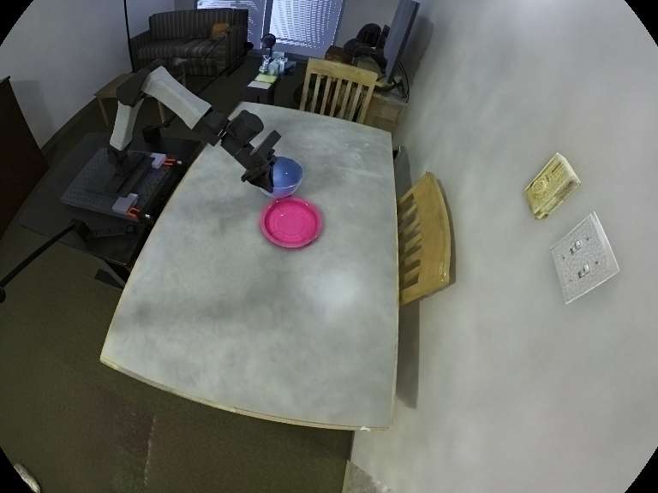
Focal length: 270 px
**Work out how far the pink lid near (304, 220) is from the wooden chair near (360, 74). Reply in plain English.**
distance from the pink lid near (304, 220) to the wooden chair near (360, 74) is roughly 1107 millimetres

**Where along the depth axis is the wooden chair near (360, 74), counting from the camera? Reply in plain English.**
Seen from the camera, the wooden chair near (360, 74) lies at a depth of 1329 millimetres.

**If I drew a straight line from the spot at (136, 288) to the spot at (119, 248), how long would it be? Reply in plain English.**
Measured point to point, the spot at (136, 288) and the spot at (119, 248) are 181 millimetres apart.

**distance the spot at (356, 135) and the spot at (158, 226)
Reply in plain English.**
The spot at (356, 135) and the spot at (158, 226) are 875 millimetres apart.

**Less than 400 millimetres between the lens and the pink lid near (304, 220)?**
no

